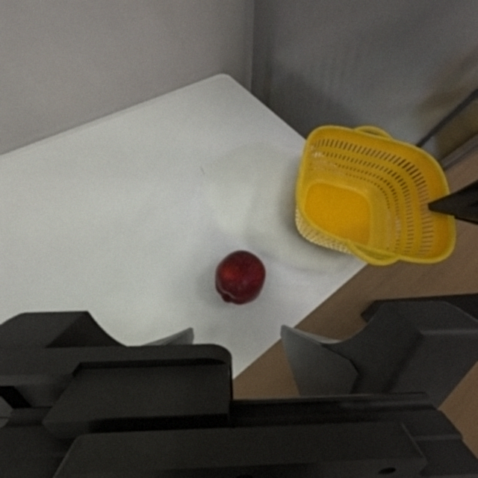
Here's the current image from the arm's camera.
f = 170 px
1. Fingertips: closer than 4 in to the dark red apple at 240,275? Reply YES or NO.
YES.
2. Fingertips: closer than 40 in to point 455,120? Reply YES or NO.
YES.
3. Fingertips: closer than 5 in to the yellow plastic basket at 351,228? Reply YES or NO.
NO.
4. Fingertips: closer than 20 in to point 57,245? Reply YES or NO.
YES.
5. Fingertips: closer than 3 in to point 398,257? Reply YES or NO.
NO.
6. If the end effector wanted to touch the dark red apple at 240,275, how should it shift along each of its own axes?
Right: 0.2 in, up: 0.4 in, forward: 2.6 in.
